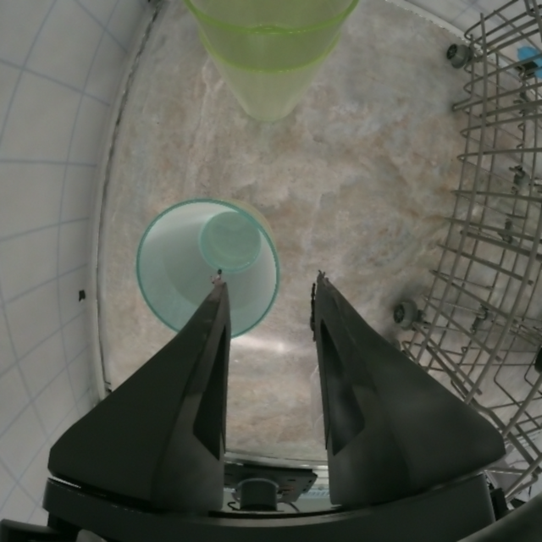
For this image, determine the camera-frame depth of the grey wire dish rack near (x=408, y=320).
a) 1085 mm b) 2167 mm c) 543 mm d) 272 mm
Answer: d)
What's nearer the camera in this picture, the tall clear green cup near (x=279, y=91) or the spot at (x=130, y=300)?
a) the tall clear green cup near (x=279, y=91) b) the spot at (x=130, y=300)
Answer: a)
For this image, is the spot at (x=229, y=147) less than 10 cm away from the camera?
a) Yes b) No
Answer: b)
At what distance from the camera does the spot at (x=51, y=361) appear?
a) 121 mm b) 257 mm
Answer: b)
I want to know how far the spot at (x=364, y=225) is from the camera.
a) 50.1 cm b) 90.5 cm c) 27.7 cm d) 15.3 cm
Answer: c)
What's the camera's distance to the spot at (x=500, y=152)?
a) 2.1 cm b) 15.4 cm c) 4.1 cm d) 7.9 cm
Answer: b)
